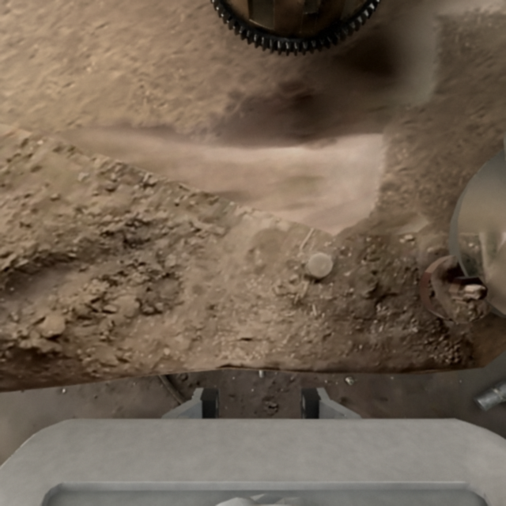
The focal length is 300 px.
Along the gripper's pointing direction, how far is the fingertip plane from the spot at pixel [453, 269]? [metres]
0.040 metres
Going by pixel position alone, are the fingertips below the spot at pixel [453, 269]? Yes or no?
yes
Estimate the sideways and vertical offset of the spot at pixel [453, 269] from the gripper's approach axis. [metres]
right 0.147 metres, then up 0.077 metres
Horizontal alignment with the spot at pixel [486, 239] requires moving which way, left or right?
right
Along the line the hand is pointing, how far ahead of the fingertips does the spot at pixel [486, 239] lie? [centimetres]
3.5 centimetres
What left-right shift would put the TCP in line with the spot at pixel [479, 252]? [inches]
right 6.4 inches
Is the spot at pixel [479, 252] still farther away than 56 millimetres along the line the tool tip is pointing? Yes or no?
no
